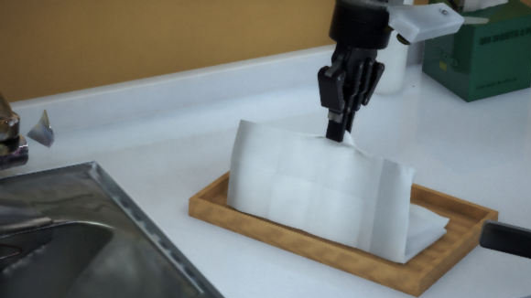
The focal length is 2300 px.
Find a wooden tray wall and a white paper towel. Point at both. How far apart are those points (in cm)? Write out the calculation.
Wooden tray wall: at (391, 273), depth ≈ 275.7 cm
White paper towel: at (336, 183), depth ≈ 282.4 cm
Difference in the image plane ≈ 12.7 cm
Depth difference = 282.4 - 275.7 = 6.7 cm
Straight-line distance = sqrt(difference in the image plane^2 + depth difference^2) = sqrt(12.7^2 + 6.7^2) = 14.4 cm
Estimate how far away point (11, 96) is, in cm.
303.2
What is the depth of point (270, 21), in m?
3.184
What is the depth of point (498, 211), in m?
2.899
